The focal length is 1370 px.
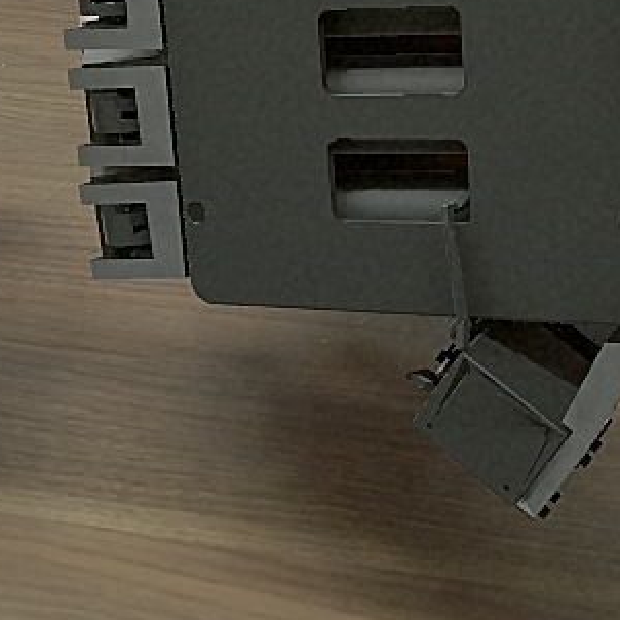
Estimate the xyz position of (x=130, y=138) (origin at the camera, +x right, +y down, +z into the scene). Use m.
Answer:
(-0.046, -0.044, 0.355)

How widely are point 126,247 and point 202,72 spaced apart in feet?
0.197

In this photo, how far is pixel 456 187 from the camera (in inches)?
12.68

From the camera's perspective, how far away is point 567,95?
0.294 metres

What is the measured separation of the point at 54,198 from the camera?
0.605 m

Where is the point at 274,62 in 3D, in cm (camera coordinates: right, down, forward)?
(-0.9, -5.8, 32.3)

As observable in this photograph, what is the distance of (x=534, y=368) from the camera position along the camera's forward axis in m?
0.322

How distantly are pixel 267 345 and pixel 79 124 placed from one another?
0.172 m

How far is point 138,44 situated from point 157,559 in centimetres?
19.6

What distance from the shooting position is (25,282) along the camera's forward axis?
565 mm

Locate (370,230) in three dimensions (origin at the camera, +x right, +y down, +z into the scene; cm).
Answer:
(1.4, -1.9, 32.5)

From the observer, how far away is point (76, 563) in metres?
0.465

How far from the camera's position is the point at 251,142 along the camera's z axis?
33.2 centimetres

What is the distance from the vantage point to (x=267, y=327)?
1.794 feet

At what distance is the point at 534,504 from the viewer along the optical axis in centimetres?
31.4

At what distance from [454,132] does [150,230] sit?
0.086 m
